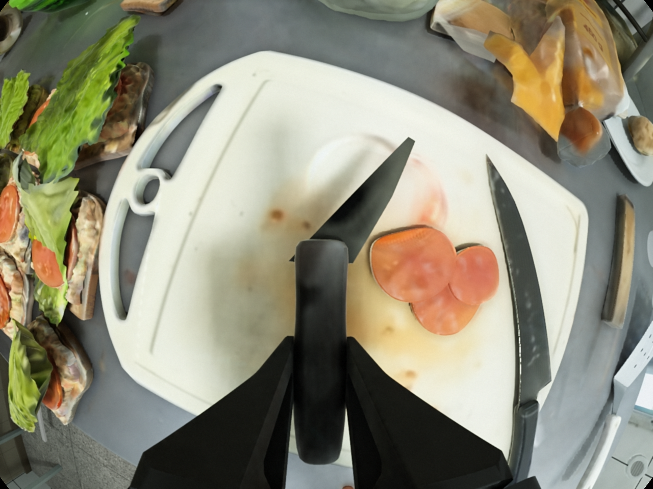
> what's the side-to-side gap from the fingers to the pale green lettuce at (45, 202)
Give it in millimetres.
206 millimetres left
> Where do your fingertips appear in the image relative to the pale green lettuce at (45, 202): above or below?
below
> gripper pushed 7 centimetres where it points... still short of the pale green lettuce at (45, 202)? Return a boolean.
false
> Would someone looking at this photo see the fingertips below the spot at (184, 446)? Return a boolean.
false
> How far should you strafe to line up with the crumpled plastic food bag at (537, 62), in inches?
6.2 inches right
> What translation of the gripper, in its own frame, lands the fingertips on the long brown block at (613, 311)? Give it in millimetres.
304 millimetres right / 51 millimetres down / 41 millimetres forward
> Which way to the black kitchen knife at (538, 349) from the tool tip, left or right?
right
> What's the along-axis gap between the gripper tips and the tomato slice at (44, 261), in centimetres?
around 4.8 centimetres
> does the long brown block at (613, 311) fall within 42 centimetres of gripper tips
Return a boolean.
true
